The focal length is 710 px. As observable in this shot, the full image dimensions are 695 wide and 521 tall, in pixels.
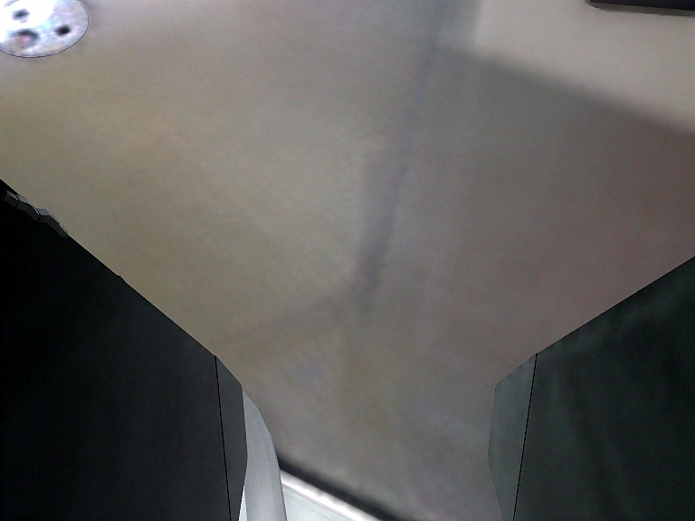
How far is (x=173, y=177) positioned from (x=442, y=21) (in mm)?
84

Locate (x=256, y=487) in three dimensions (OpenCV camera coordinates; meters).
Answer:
(-0.015, 0.036, 0.114)

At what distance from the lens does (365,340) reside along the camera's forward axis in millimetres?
134

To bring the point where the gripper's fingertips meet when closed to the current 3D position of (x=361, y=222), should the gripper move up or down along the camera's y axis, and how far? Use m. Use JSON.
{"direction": "up", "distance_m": 0.021}

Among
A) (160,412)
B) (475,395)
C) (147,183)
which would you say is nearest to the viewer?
(160,412)

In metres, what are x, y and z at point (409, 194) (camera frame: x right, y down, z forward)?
(0.013, -0.014, 0.154)

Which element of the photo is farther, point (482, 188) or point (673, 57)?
point (673, 57)

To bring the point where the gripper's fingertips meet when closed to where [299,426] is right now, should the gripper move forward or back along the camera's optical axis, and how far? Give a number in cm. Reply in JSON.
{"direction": "forward", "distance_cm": 3.8}

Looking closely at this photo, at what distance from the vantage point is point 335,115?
0.545ft

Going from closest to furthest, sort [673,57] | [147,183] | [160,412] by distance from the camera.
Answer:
[160,412]
[147,183]
[673,57]

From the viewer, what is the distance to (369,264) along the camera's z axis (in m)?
0.143

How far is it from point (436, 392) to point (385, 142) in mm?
61

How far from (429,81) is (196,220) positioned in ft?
0.222

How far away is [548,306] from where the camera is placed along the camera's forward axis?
0.459 ft

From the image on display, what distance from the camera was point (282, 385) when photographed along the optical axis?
128mm

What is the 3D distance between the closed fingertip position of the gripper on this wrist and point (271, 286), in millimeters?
57

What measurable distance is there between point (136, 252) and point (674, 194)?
0.381ft

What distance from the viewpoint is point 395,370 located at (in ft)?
0.428

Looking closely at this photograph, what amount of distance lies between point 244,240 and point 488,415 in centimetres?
5.9

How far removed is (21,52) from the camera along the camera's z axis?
17.2 cm

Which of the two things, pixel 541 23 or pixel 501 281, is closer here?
pixel 501 281

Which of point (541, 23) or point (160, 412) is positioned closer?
point (160, 412)

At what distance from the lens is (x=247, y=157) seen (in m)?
0.158

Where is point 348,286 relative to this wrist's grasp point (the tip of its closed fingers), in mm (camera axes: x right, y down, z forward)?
(-2, -8, 54)

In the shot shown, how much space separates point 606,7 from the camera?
0.194 m

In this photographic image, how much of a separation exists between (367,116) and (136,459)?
0.130 m

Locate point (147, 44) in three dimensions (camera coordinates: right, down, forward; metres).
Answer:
(-0.049, -0.053, 0.177)
